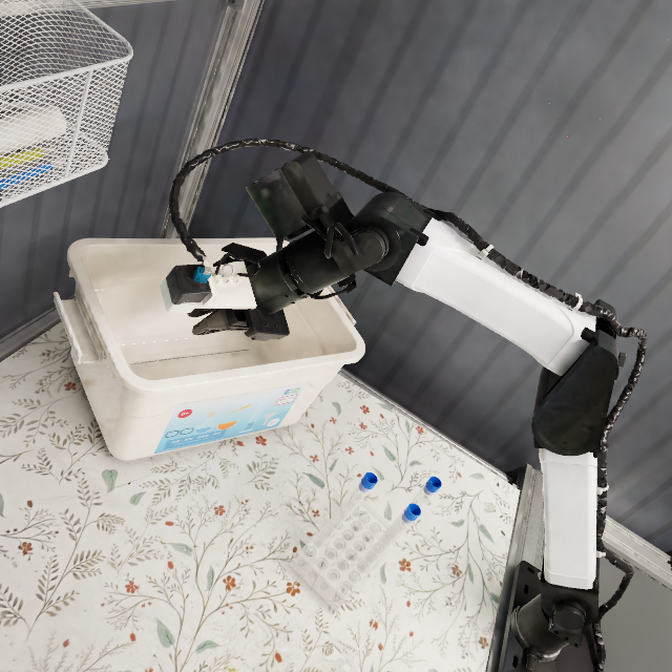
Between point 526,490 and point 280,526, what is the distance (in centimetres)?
44.5

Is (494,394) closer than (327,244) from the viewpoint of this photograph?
No

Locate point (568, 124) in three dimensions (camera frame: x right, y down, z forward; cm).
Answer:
(28.9, -26.3, 80.1)

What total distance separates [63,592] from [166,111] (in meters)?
0.618

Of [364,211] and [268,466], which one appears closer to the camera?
[364,211]

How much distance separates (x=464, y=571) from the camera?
87.1cm

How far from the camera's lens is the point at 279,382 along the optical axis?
2.595 feet

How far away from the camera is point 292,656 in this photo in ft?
2.282

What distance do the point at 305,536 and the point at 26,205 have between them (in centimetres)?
51.6

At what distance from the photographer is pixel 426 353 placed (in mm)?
1049

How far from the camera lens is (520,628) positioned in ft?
2.647

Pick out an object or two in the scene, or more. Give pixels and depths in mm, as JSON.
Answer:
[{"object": "clear test tube", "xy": [394, 531], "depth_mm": 708}, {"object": "mesh basket", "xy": [104, 161], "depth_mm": 582}]

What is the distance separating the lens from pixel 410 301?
101.1 cm

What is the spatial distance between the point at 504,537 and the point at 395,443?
8.16 inches

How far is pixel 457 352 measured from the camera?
3.360 ft

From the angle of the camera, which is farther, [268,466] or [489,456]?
[489,456]

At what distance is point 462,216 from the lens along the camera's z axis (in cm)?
91.0

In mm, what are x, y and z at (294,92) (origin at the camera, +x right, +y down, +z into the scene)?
(-59, -346, 918)
